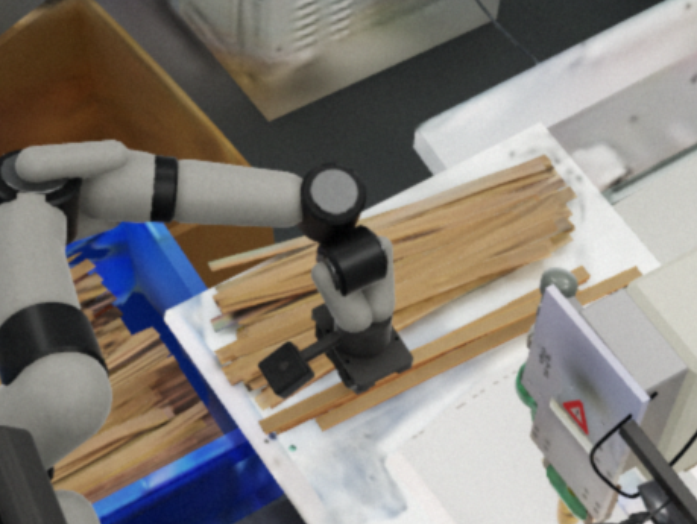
Q1. What's the range from the camera to the spot at pixel (x=553, y=494)?
A1. 196 centimeters

Q2. Estimate the real-world distance between the spot at pixel (x=441, y=242) and the spot at pixel (x=23, y=114).
A2. 117 centimeters

Q3. Say the depth of the spot at pixel (x=529, y=385).
A3. 176 centimeters

Q4. distance camera the spot at pixel (x=410, y=518)
A4. 194 centimeters

